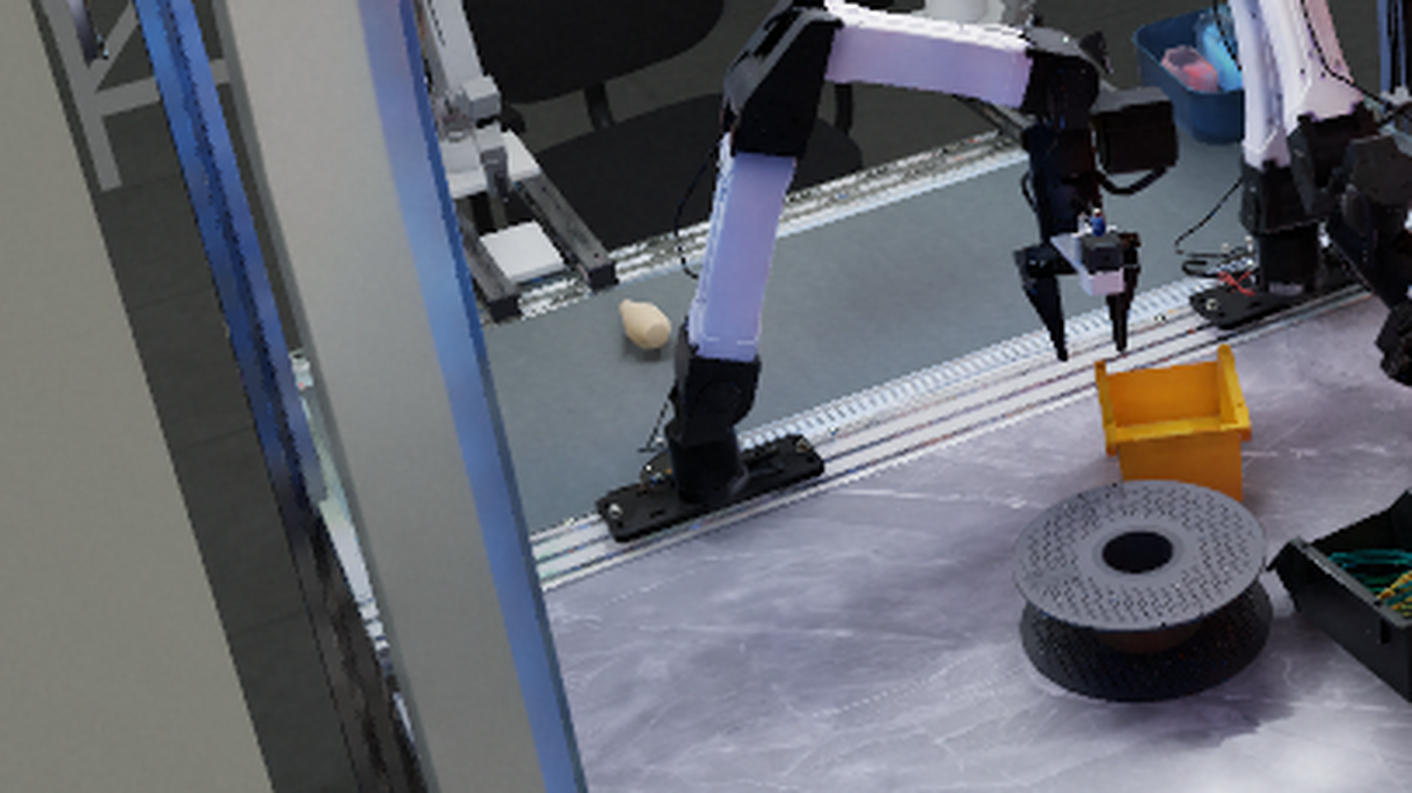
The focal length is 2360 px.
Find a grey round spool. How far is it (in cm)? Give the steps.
Position in the image: (1121, 558)
Edges: (1026, 603), (1258, 580)
Span in pixels = √((1258 − 1026)² + (603 − 580)²) = 233 px
True span ≈ 17.6 cm
Distance = focal length × true span / span in pixels = 2360 × 17.6 / 233 = 178.3 cm
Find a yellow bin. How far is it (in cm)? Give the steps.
Position in the image: (1198, 401)
Edges: (1103, 437), (1248, 420)
Span in pixels = √((1248 − 1103)² + (437 − 420)²) = 146 px
True span ≈ 12.1 cm
Distance = focal length × true span / span in pixels = 2360 × 12.1 / 146 = 195.6 cm
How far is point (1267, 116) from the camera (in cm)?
220.4
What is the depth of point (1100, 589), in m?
1.797
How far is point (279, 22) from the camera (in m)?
0.976
